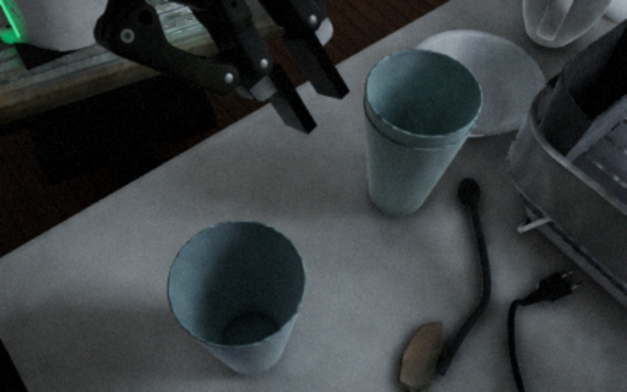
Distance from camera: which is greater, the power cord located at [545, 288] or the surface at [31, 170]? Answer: Farther: the surface at [31, 170]
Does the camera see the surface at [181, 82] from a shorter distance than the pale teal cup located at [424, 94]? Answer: nope
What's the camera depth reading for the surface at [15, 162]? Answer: It's about 1656 millimetres away.
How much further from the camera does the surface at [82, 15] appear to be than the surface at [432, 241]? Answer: Close to 207 millimetres.
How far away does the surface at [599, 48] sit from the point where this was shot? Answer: Its depth is about 453 millimetres.
